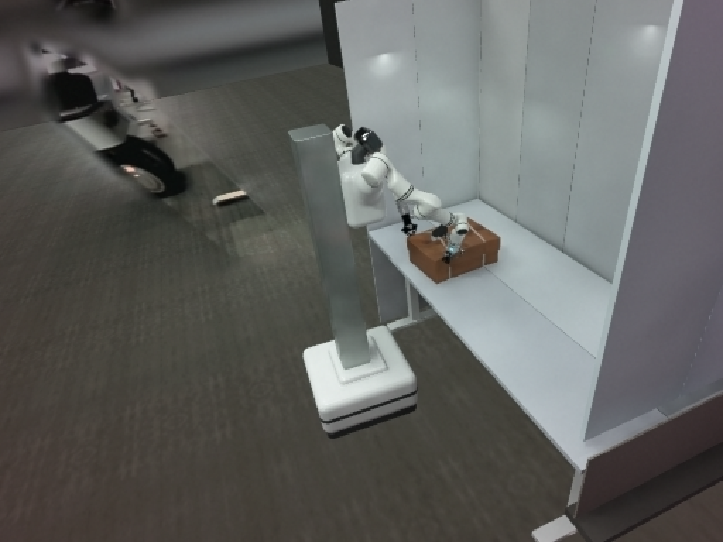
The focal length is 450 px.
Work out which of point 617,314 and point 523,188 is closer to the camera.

point 617,314

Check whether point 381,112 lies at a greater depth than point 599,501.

Yes

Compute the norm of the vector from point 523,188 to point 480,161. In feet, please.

1.4

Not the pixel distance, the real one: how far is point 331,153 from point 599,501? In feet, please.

5.2

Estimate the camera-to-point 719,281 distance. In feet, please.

4.1

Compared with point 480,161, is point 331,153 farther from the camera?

No

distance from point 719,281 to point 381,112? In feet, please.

5.8

